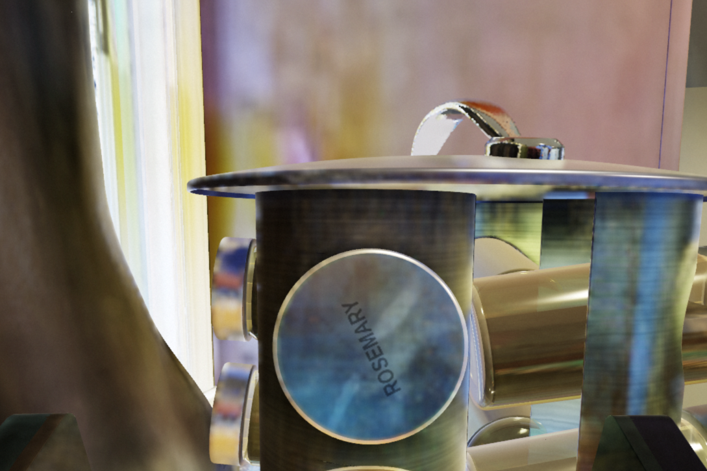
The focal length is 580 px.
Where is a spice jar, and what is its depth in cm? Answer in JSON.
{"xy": [388, 352], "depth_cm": 12.9}
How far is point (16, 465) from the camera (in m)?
0.063
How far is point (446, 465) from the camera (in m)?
0.168
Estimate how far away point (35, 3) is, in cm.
50.8
